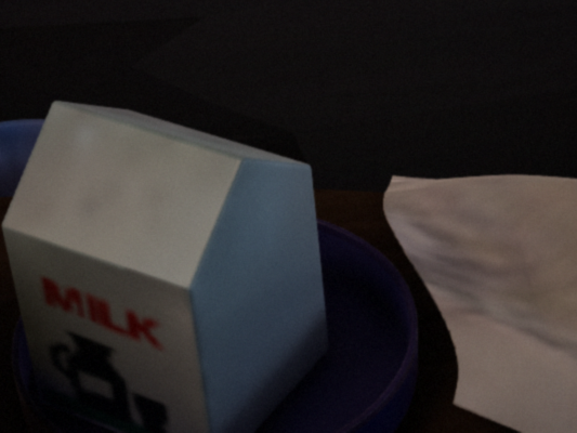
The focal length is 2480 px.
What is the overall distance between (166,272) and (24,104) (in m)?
1.019

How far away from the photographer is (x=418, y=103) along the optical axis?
1.539m

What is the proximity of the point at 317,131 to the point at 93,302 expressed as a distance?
3.309 feet

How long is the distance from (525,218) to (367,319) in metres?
0.050

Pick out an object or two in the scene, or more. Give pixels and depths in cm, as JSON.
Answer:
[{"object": "container", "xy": [174, 220], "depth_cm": 52.5}]

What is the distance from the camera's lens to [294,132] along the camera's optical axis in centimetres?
154.4

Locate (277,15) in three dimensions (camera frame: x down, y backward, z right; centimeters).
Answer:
(-12.2, -151.4, -0.7)

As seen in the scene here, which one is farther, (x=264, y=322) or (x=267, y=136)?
(x=267, y=136)

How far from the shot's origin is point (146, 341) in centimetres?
53.8

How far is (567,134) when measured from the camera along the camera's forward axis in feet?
5.093

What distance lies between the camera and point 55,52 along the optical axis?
4.976 feet

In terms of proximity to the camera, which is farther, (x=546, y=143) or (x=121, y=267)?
(x=546, y=143)

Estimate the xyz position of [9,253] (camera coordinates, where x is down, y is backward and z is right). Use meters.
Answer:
(0.008, -0.547, -0.061)

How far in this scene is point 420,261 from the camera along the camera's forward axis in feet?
1.934

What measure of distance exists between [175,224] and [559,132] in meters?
1.047

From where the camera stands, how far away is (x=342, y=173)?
5.110ft

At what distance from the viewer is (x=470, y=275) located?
59.3 cm

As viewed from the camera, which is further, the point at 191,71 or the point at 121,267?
the point at 191,71
